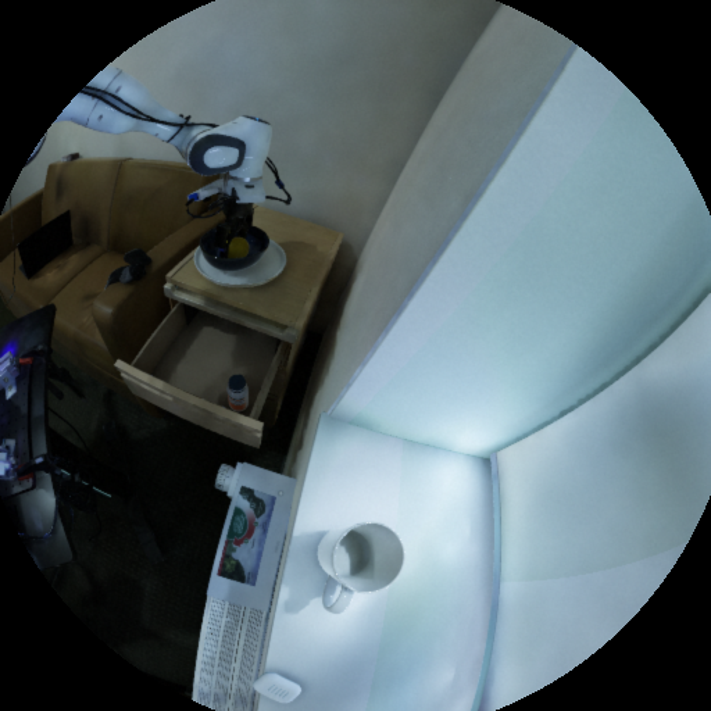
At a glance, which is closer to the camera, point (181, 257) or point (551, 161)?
point (551, 161)

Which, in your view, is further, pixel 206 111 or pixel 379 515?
pixel 206 111

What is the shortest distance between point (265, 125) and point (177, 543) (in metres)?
1.323

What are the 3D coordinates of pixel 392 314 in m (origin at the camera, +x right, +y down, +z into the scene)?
(0.039, -0.043, 0.272)

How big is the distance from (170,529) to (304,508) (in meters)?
0.873

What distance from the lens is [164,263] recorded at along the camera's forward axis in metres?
0.599

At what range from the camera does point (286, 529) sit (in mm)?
432

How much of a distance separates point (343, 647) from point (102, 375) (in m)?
1.231

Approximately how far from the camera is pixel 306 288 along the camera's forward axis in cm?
68.2

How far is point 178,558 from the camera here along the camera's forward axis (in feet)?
2.067

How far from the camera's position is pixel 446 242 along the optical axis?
19.7 cm

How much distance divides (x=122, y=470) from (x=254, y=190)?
1.100 meters

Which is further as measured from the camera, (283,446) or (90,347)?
(283,446)

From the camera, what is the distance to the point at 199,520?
767mm

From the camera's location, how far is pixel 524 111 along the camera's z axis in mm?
104

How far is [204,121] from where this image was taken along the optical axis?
617 millimetres

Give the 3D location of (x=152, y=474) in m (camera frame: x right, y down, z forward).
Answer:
(-0.843, 0.492, 0.782)
